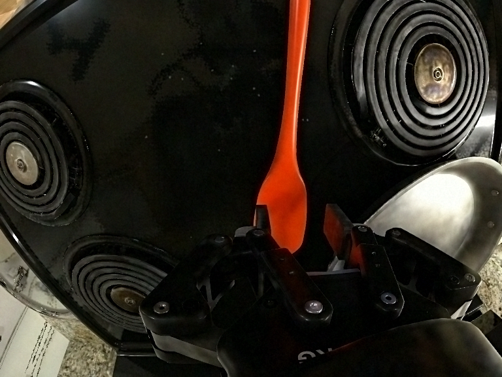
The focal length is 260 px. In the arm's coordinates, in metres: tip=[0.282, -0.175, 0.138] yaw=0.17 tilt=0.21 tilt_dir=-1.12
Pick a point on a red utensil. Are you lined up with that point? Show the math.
Red utensil: at (287, 188)
Where the gripper would land: (278, 171)
Offset right in the picture ≈ 0.010 m
Offset up in the picture ≈ -0.020 m
Picture right, in the arm's axes = (cos(yaw), sin(yaw)) = (cos(0.17), sin(0.17)) = (0.986, 0.169)
Picture up, in the arm's axes = (-sin(yaw), cos(yaw)) = (-0.169, 0.986)
Move = offset right × picture right + offset up × picture up = 0.010 × (0.986, 0.169) + (-0.020) × (-0.169, 0.986) = (0.013, -0.018) m
Goal = tip + move = (0.282, -0.175) + (0.013, -0.018) = (0.295, -0.193) m
Length of the move = √(0.013² + (-0.018)²) = 0.022 m
Lined up (within 0.02 m)? 0.022 ≥ 0.02, so no
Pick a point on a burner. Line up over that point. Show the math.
Burner: at (133, 289)
Where the gripper would land: (278, 171)
Offset right in the picture ≈ -0.184 m
Offset up in the picture ≈ -0.171 m
Picture right, in the arm's axes = (cos(yaw), sin(yaw)) = (cos(0.17), sin(0.17)) = (0.986, 0.169)
Picture up, in the arm's axes = (-sin(yaw), cos(yaw)) = (-0.169, 0.986)
Move = offset right × picture right + offset up × picture up = -0.184 × (0.986, 0.169) + (-0.171) × (-0.169, 0.986) = (-0.153, -0.200) m
Goal = tip + move = (0.282, -0.175) + (-0.153, -0.200) = (0.129, -0.375) m
Length of the move = √((-0.153)² + (-0.200)²) = 0.252 m
Lined up before the move (within 0.02 m)? 0.252 ≥ 0.02, so no
